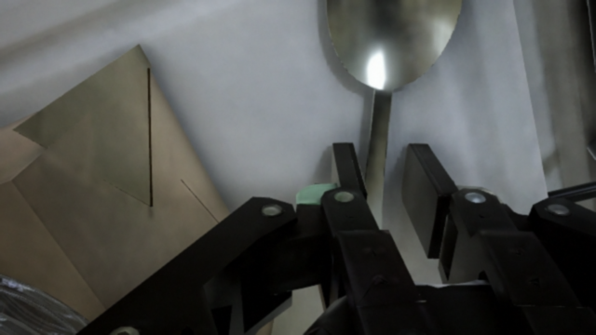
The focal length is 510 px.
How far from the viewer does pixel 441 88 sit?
16.1cm

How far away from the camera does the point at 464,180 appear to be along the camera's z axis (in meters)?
0.17

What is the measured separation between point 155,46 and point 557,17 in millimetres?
154

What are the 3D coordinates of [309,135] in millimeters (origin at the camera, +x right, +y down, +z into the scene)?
(4, -11, 173)

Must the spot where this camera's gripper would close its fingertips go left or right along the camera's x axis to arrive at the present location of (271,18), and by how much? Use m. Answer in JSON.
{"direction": "left", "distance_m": 0.035}

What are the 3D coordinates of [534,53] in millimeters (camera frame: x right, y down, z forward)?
(101, -49, 216)

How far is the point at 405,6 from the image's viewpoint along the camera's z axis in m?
0.15

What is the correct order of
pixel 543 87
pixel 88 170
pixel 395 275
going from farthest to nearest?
pixel 543 87, pixel 88 170, pixel 395 275

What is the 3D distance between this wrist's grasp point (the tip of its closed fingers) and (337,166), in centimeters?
2.8

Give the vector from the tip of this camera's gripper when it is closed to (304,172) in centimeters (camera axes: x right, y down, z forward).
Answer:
(-2.5, 0.1, 0.8)

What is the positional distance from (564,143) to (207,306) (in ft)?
0.65

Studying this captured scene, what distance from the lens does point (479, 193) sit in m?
0.13

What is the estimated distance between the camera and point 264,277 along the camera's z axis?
0.396 ft

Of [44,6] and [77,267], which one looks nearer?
[77,267]

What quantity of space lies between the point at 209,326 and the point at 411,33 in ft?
0.34

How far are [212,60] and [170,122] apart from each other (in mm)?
25

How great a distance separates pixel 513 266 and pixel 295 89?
9.3 centimetres

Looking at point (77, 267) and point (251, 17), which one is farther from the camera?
point (251, 17)

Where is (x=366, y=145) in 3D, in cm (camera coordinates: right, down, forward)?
(2.3, -0.7, 17.3)

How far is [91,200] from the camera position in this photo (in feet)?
0.40

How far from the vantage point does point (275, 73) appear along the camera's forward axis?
0.538ft

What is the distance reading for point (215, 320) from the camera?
109 mm

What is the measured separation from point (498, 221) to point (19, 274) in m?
0.11

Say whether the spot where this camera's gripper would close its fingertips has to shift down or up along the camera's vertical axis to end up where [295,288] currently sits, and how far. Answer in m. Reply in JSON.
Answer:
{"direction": "down", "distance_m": 0.029}

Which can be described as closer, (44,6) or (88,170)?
(88,170)

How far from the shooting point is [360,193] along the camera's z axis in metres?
0.13

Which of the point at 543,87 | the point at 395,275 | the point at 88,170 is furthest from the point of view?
the point at 543,87
